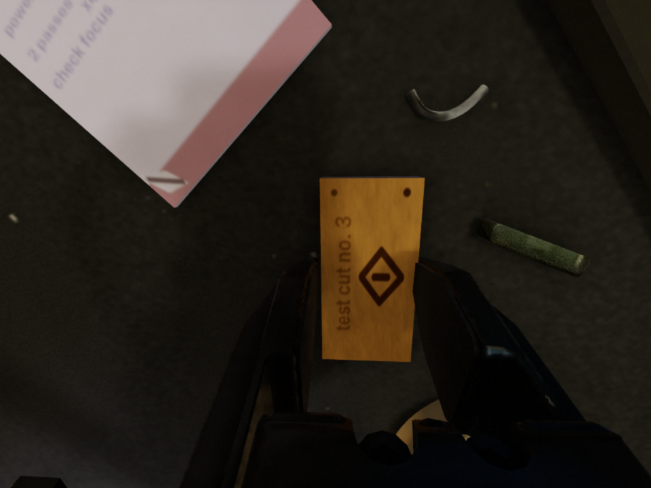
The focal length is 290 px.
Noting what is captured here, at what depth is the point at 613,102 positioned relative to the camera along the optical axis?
0.093 metres

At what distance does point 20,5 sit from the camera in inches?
3.79

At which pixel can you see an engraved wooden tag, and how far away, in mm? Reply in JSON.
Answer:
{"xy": [354, 301], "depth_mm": 104}

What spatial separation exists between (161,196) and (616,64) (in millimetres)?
151

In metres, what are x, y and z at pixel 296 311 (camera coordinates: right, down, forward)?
(-0.006, 0.015, 0.066)

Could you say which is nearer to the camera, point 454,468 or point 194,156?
point 454,468

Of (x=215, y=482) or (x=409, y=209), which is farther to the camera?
(x=409, y=209)

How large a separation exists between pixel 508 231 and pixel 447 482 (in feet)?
0.320

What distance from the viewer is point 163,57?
3.88 inches

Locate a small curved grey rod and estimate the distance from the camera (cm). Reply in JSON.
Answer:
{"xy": [440, 118], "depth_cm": 10.0}

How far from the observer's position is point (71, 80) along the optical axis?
0.102 meters

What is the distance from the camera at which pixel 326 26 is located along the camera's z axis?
0.094 meters

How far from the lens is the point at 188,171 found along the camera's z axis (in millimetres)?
108

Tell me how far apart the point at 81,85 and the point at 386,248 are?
0.118 m

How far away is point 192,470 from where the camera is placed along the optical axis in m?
0.045

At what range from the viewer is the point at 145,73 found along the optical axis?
0.100 meters

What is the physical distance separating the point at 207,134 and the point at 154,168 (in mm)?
24

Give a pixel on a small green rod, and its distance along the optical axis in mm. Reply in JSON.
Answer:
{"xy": [516, 238], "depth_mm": 102}

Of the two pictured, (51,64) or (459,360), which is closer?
(459,360)

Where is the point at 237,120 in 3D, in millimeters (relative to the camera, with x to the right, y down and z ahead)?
(-31, -43, 103)
